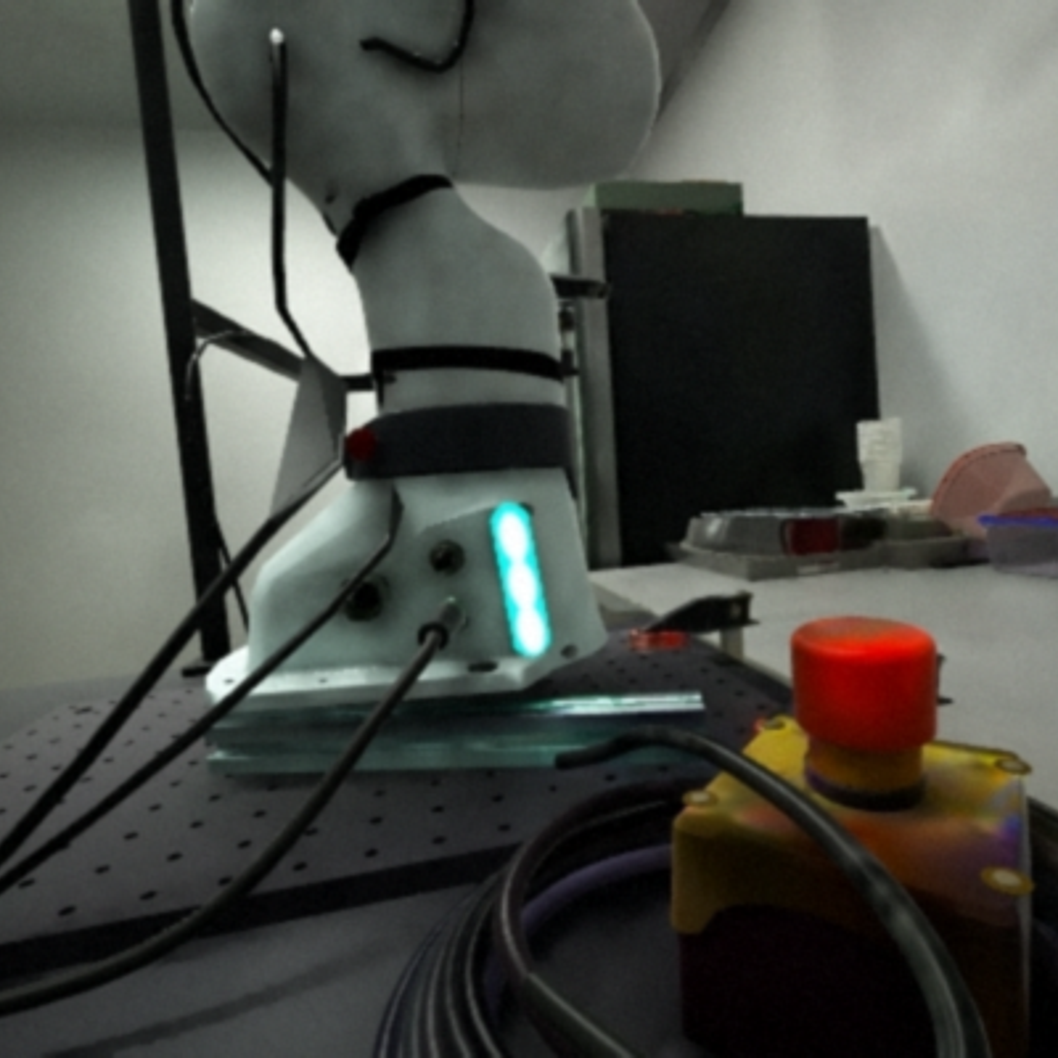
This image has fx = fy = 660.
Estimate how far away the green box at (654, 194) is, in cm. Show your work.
Real size ≈ 40.1 cm
Edge pixels: (587, 193), (742, 196)
Size in pixels = √((742 − 587)² + (196 − 193)²) = 155 px
Distance = focal length × real size / size in pixels = 660 × 40.1 / 155 = 170.7 cm
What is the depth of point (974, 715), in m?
0.467
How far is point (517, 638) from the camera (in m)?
0.330
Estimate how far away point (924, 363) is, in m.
1.453
